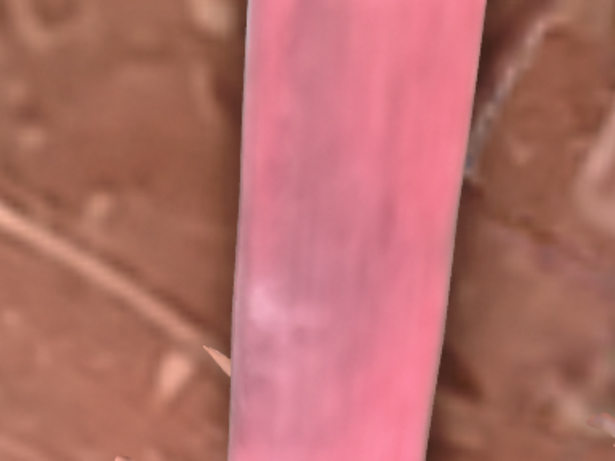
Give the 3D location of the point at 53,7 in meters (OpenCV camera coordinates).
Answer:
(-0.048, -0.042, 0.176)

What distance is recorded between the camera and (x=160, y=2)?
176mm

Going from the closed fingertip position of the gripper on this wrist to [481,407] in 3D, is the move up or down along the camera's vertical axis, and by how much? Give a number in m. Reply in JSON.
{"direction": "down", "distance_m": 0.030}

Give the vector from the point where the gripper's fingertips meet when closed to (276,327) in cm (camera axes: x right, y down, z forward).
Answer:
(0.1, 1.1, 9.9)

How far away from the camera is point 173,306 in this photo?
19.8cm

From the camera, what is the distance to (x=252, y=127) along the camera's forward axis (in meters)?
0.172

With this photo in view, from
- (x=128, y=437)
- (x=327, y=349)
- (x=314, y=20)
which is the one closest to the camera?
(x=314, y=20)

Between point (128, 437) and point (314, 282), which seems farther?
point (128, 437)

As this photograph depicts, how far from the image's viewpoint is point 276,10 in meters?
0.162

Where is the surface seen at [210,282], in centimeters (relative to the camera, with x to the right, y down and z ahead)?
(-2.1, 1.1, 19.8)

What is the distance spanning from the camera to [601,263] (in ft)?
0.630

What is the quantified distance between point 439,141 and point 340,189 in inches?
0.79

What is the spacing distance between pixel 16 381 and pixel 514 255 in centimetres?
11.1

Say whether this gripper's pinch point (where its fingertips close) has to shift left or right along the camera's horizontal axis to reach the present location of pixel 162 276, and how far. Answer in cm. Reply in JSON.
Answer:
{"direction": "left", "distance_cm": 2.4}

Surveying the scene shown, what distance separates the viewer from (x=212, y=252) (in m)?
0.197

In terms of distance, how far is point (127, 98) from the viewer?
0.186 meters

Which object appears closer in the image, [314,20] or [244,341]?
[314,20]

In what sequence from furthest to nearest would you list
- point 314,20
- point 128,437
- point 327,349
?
point 128,437
point 327,349
point 314,20

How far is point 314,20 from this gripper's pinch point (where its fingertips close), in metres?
0.087

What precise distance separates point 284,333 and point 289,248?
18 millimetres

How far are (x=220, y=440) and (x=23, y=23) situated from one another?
0.318 ft

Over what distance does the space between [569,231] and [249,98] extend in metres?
0.072

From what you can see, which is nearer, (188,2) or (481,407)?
(188,2)

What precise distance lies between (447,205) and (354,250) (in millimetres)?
19

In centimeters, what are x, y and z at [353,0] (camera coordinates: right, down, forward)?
(0.8, -3.9, 15.7)

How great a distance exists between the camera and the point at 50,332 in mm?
199

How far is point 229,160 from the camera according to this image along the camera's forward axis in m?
0.191
